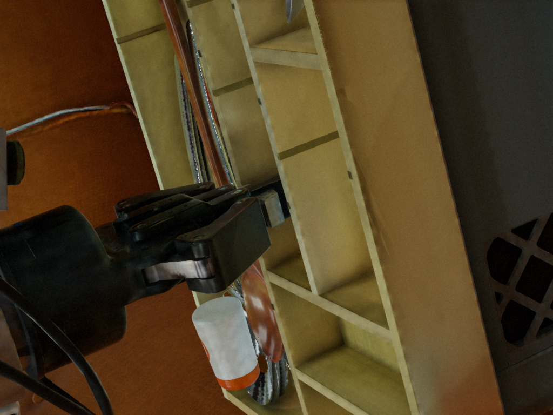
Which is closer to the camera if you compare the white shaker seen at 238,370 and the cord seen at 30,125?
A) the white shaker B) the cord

A

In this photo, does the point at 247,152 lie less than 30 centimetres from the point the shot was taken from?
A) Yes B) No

B

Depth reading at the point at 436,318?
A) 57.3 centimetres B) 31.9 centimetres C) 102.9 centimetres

A

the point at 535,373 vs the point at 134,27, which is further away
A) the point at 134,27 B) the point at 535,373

A

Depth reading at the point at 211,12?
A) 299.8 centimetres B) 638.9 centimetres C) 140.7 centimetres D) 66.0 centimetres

D

